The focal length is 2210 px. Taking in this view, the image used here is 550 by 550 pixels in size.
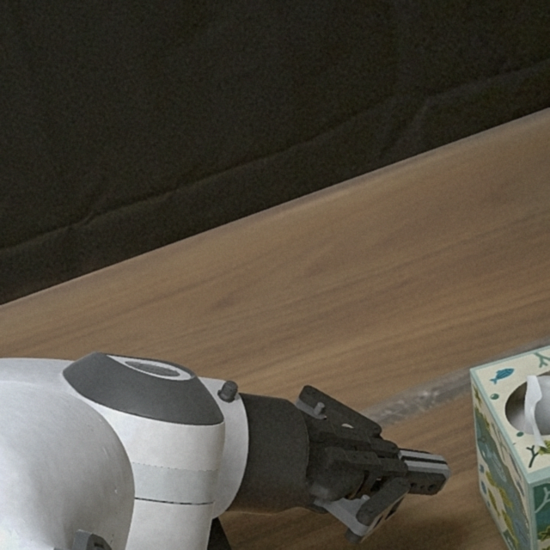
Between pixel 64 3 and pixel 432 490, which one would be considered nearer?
pixel 432 490

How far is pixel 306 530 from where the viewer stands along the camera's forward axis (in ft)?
5.200

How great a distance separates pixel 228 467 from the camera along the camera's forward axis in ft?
4.412

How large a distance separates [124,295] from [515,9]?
0.397 metres

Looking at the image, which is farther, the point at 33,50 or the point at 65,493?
the point at 33,50

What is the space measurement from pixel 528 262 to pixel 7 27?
455mm

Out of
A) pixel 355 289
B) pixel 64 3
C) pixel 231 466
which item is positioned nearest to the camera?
pixel 231 466

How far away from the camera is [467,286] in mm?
1747

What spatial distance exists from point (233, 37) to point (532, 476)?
0.466 meters

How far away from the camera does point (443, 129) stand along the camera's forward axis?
1880 mm

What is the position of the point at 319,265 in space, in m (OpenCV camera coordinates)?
(0.036, -0.007, 1.781)

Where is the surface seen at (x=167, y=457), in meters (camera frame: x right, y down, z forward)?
(-0.059, 0.101, 1.220)

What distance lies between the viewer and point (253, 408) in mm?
1375

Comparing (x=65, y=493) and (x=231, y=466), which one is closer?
(x=65, y=493)

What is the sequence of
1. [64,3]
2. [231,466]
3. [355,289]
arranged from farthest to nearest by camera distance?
[355,289] > [64,3] > [231,466]

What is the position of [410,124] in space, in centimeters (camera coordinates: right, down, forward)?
(11.4, -12.7, 186.0)

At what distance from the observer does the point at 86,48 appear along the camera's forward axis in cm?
166.4

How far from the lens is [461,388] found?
1.669m

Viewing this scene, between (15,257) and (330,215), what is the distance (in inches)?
10.25

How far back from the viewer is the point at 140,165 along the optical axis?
1760 mm

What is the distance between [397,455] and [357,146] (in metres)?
0.454

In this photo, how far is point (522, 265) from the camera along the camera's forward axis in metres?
1.757

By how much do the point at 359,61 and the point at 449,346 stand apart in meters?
0.250
